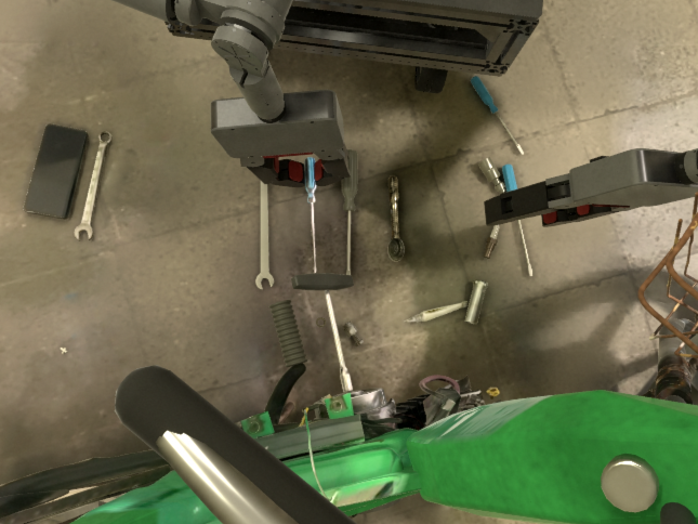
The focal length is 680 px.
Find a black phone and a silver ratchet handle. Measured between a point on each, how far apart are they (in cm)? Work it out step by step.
Black phone: pixel (56, 199), depth ≈ 120.5 cm
Silver ratchet handle: pixel (398, 251), depth ≈ 121.1 cm
Gap across the image ≈ 61.7 cm
Depth gap = 121.1 - 120.5 = 0.6 cm
Total distance = √(gap across the image² + depth gap²) = √(61.7² + 0.6²) = 61.7 cm
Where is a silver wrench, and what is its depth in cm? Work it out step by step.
Position in the image: (93, 195)
Opposite edges: (84, 230), (109, 132)
Size in pixels = √((109 - 84)² + (230 - 132)²) = 101 px
True size ≈ 18.4 cm
Depth = focal length × true size / size in pixels = 680 × 18.4 / 101 = 123.9 cm
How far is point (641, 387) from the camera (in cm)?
122.9
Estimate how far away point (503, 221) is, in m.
1.048
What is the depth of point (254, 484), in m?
0.273
